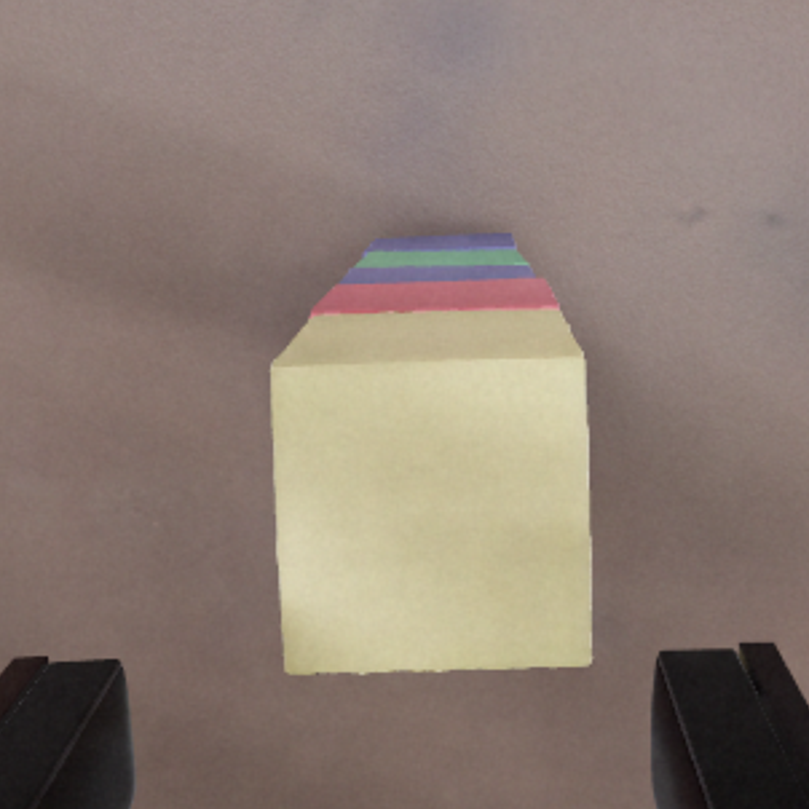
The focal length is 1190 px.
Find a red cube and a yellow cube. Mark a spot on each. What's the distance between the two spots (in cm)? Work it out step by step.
Red cube: at (499, 293), depth ≈ 30.5 cm
Yellow cube: at (459, 553), depth ≈ 22.7 cm
Difference across the image ≈ 4.8 cm
Depth difference = 30.5 - 22.7 = 7.8 cm
Total distance = sqrt(difference across the image^2 + depth difference^2) = sqrt(4.8^2 + 7.8^2) = 9.2 cm
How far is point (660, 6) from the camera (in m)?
0.500
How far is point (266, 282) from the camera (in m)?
0.514
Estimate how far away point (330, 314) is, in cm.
28.0
